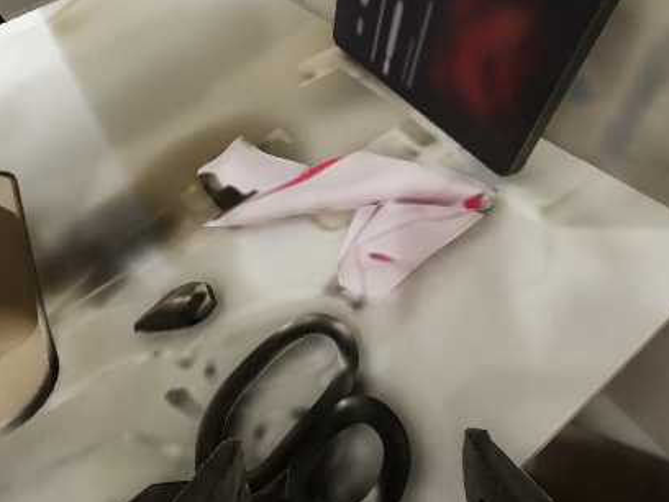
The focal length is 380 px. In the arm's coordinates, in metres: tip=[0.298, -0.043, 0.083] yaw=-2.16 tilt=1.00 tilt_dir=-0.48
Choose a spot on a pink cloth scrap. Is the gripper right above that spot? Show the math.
Pink cloth scrap: at (409, 233)
Spot straight below the gripper: (374, 460)
Offset right in the image ≈ 0.022 m
Offset up in the image ≈ 0.084 m
Image right, in the arm's axes = (cos(yaw), sin(yaw)) = (cos(-2.16), sin(-2.16)) = (-0.556, -0.831)
Image up, in the arm's axes = (-sin(yaw), cos(yaw)) = (0.831, -0.556)
Move = offset right * image right + offset up * image up = 0.022 * (-0.556, -0.831) + 0.084 * (0.831, -0.556) = (0.058, -0.065) m
Goal = tip + move = (0.298, -0.043) + (0.058, -0.065) = (0.356, -0.108) m
Distance to move = sqrt(0.058^2 + (-0.065)^2) = 0.087 m
Lined up (within 0.02 m)? 0.087 >= 0.02, so no
